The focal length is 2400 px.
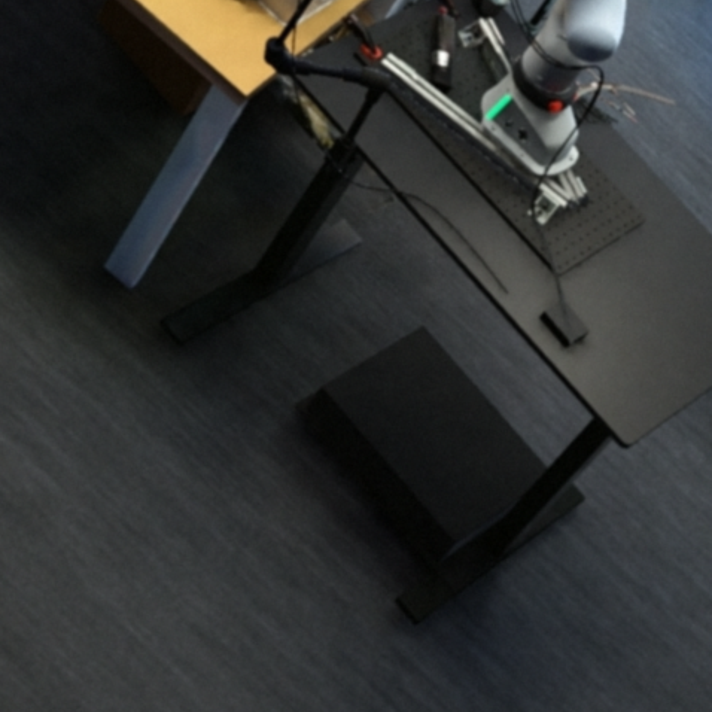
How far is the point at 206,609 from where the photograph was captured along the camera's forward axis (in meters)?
4.91

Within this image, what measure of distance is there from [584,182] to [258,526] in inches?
39.62

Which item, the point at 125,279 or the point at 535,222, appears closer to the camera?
the point at 535,222

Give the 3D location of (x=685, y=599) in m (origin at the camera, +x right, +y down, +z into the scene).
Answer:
(0.756, 0.558, 5.487)

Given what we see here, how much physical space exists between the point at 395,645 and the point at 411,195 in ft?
3.36

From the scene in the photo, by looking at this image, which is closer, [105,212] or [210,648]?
[210,648]

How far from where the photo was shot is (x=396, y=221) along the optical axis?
5.77 meters

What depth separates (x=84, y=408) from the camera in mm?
5060

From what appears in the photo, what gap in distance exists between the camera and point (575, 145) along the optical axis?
4.88 metres

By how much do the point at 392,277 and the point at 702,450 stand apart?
86.4 cm

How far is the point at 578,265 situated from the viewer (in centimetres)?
469.9

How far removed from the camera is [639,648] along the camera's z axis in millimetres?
5344

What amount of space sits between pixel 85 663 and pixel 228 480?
587 millimetres

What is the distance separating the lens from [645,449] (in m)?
5.70

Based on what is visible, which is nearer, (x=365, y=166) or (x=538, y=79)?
(x=538, y=79)

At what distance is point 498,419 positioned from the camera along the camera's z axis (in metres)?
5.37

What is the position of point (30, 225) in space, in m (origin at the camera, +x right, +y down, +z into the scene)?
(-0.713, -0.286, 5.278)
